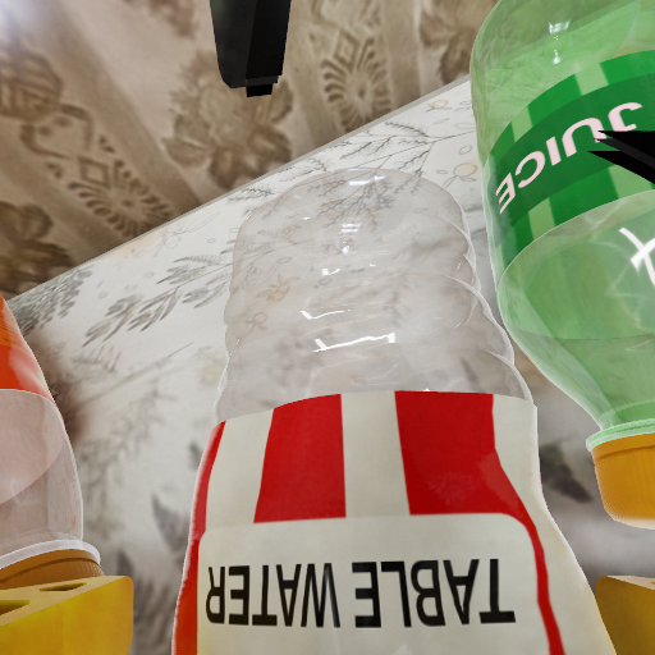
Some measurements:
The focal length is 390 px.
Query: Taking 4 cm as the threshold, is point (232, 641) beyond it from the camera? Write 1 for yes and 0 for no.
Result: 1
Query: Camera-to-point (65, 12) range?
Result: ~15 cm
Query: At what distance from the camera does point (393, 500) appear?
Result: ~6 cm
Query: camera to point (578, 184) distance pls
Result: ~8 cm
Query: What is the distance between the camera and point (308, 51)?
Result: ~19 cm
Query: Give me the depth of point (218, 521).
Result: ~7 cm
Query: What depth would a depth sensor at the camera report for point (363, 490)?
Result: ~7 cm
